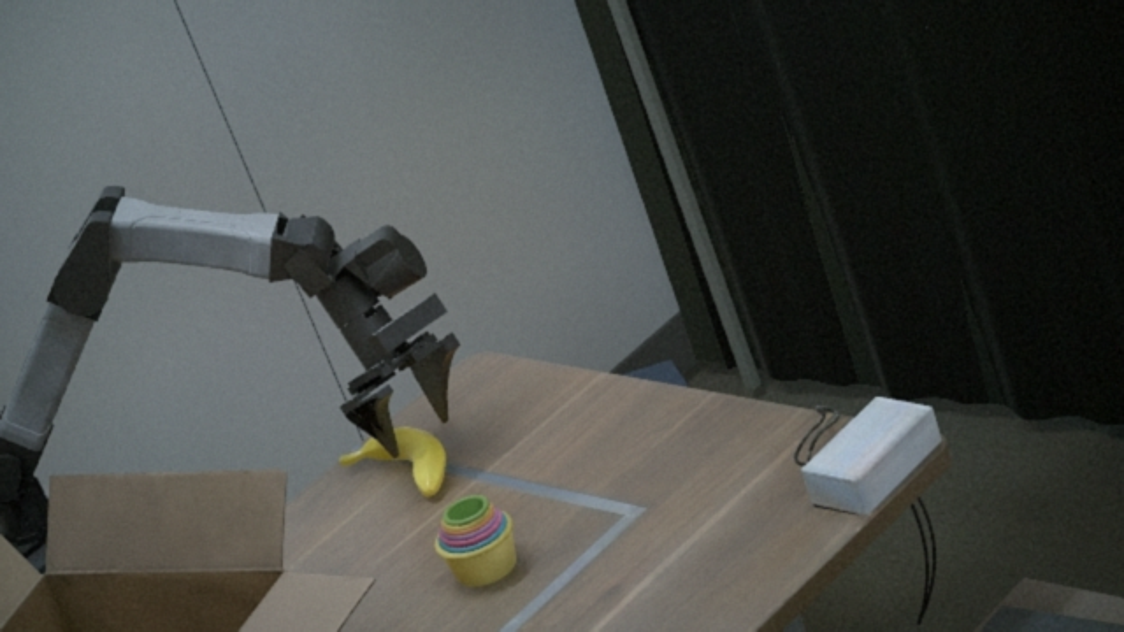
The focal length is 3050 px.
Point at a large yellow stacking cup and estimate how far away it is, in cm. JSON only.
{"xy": [497, 555], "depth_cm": 318.6}
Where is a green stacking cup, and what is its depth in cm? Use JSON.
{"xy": [457, 513], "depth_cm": 321.4}
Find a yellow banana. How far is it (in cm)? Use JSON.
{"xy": [431, 459], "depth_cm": 341.1}
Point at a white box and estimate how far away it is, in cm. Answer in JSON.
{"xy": [845, 483], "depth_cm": 307.5}
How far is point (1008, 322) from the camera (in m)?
4.71
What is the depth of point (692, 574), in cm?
309.3
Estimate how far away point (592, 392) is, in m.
3.50
